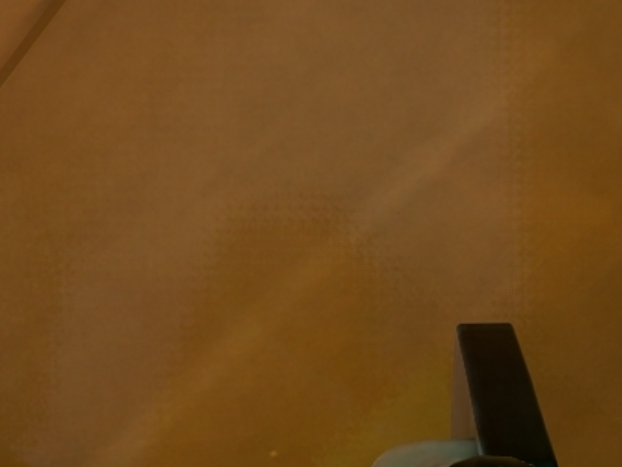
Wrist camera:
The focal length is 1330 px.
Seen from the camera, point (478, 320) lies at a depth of 29 cm.
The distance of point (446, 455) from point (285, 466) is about 19 cm.
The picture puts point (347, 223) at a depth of 27 cm.
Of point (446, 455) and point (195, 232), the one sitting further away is point (195, 232).
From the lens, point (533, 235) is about 27 cm away.
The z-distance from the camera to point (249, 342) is 29 cm.
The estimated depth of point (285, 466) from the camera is 32 cm.
